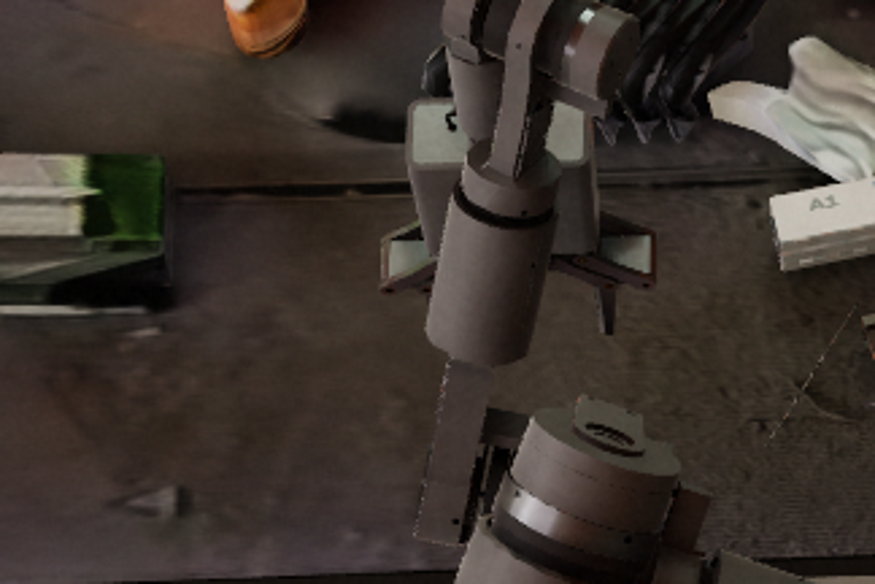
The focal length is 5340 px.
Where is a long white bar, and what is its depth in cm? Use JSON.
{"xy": [816, 228], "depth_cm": 313.8}
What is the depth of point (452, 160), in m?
2.821
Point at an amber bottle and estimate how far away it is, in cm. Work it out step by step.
Location: (284, 20)
Edge pixels: (229, 27), (307, 6)
Span in pixels = sqrt((307 - 229)**2 + (27 - 6)**2) = 81 px
Real span ~ 4.9 cm
Depth = focal length * real span / span in pixels = 5340 * 4.9 / 81 = 323.0 cm
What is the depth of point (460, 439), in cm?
281.4
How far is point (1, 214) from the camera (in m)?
3.175
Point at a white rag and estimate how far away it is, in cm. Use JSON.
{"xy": [862, 117], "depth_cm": 321.2}
